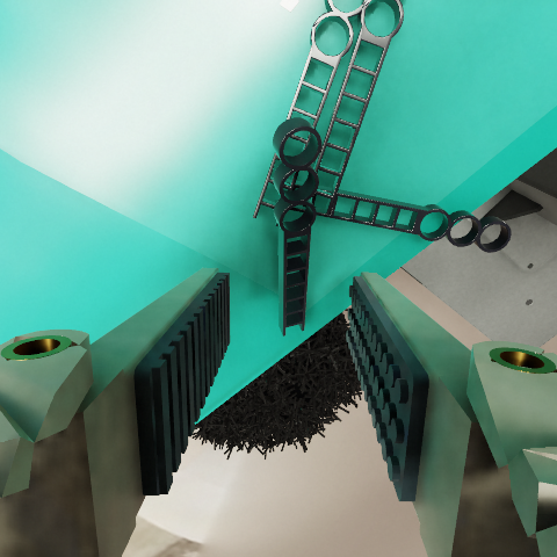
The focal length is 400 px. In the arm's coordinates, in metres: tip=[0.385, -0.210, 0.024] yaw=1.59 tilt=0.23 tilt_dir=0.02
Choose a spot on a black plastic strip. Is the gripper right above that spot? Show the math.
Black plastic strip: at (291, 316)
Spot straight below the gripper: (290, 267)
Error right in the image ≈ 0.001 m
Error up in the image ≈ -0.015 m
Image right, in the arm's axes = (cos(yaw), sin(yaw)) = (cos(1.59), sin(1.59)) = (-0.019, 1.000)
Image up, in the arm's axes = (-sin(yaw), cos(yaw)) = (-1.000, -0.019)
Move = error right × image right + error up × image up = 0.001 × (-0.019, 1.000) + (-0.015) × (-1.000, -0.019) = (0.015, 0.001) m
New position = tip + move = (0.385, -0.210) + (0.015, 0.001) = (0.400, -0.209) m
Distance to move = √(0.015² + 0.001²) = 0.015 m
Lined up (within 0.02 m)? 0.015 < 0.02, so yes
